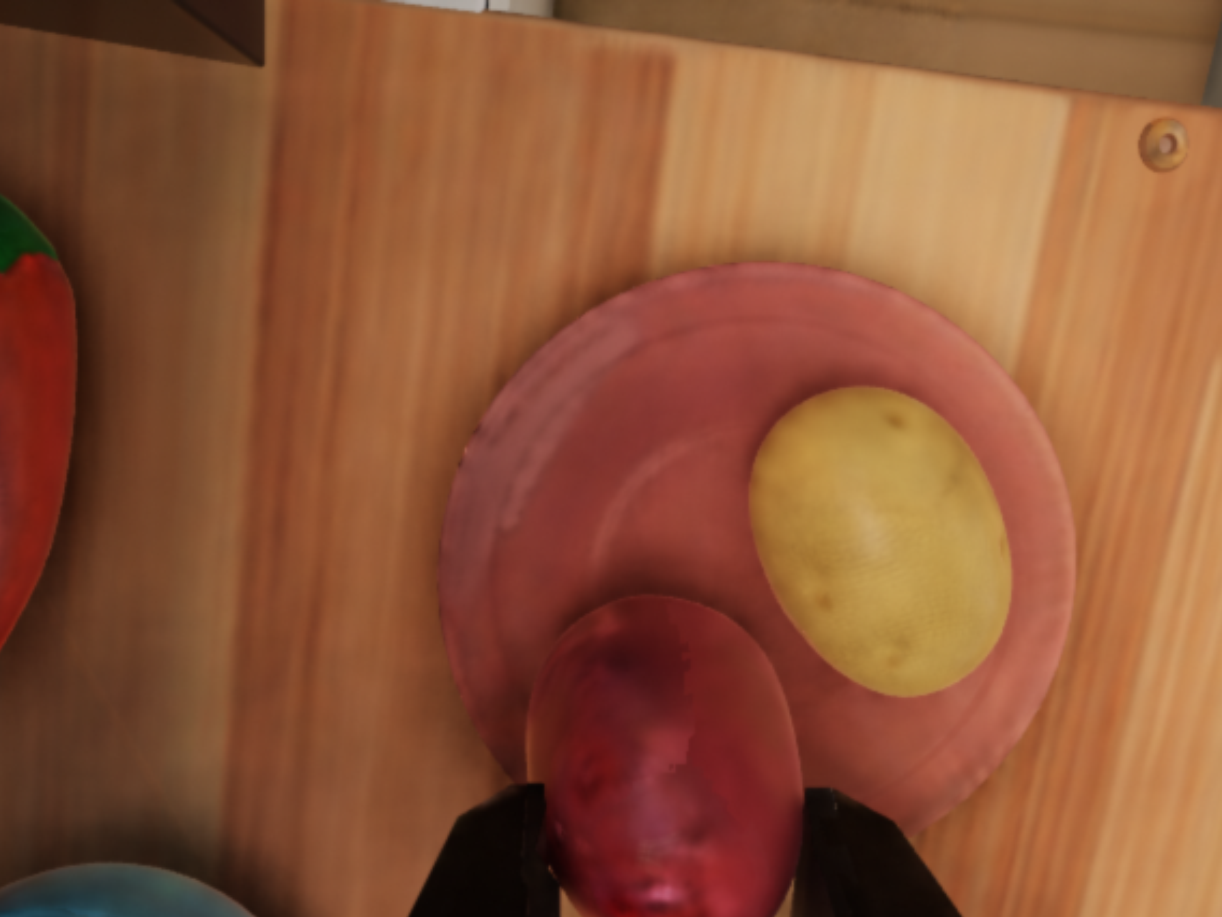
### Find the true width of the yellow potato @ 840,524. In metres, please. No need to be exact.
0.03 m

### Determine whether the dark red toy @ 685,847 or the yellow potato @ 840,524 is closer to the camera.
the dark red toy

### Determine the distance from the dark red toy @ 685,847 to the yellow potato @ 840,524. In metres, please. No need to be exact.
0.05 m

